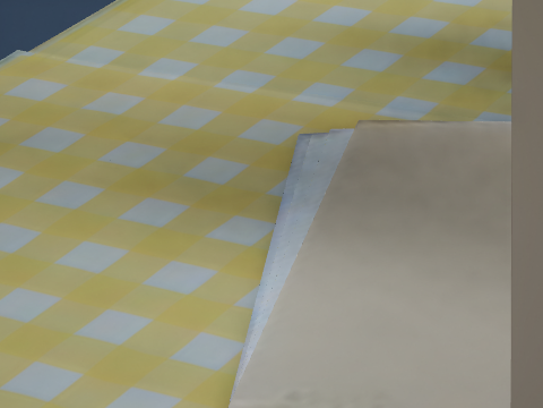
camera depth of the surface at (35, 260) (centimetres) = 116.9
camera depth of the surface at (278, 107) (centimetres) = 131.3
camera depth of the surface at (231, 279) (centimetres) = 113.0
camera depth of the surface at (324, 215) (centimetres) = 116.5
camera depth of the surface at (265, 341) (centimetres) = 105.5
